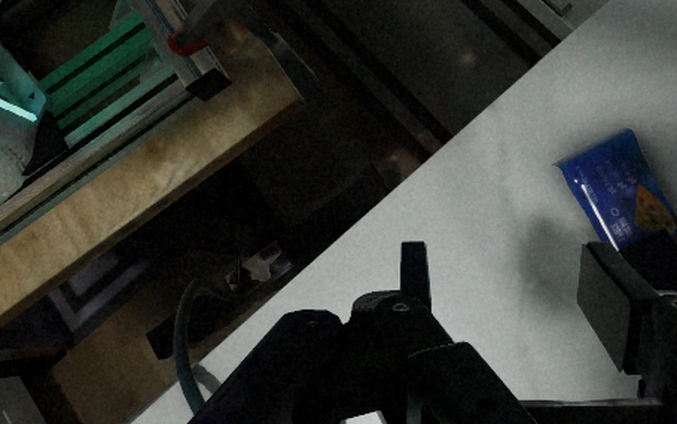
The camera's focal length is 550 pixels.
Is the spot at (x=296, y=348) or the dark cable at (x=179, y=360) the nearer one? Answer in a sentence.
Looking at the spot at (x=296, y=348) and the dark cable at (x=179, y=360), the camera sits closer to the spot at (x=296, y=348).

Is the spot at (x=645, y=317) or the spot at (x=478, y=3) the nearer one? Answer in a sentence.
Looking at the spot at (x=645, y=317) and the spot at (x=478, y=3), the camera sits closer to the spot at (x=645, y=317).

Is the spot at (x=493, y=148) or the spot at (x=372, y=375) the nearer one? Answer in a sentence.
Looking at the spot at (x=493, y=148) and the spot at (x=372, y=375), the camera sits closer to the spot at (x=372, y=375).

